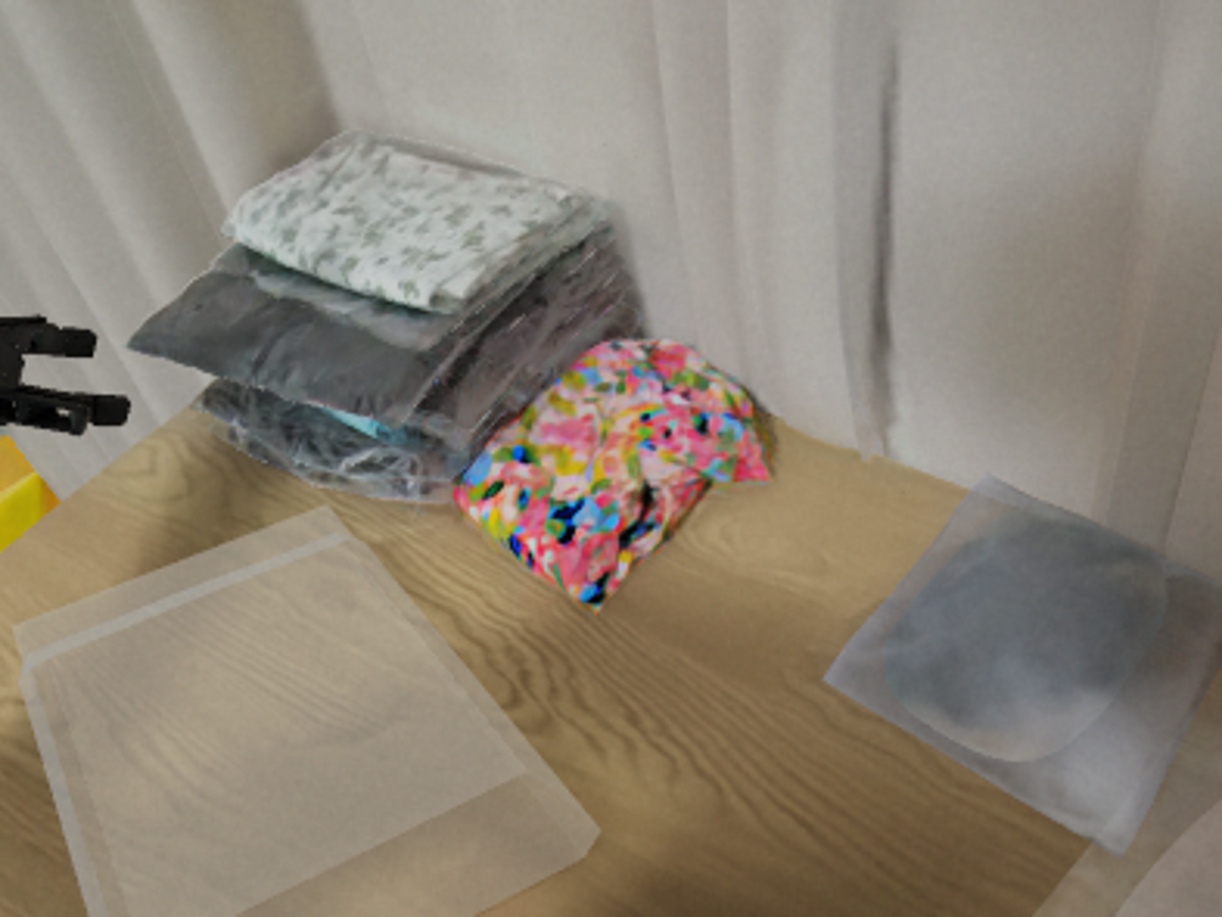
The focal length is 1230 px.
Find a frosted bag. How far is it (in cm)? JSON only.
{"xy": [1077, 607], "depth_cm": 79.5}
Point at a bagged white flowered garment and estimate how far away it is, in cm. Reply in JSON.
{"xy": [352, 188], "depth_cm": 96.3}
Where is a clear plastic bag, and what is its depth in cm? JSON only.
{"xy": [300, 738], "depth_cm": 76.5}
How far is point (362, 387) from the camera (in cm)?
83.3
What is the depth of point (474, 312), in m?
0.862
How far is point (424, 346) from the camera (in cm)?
82.5
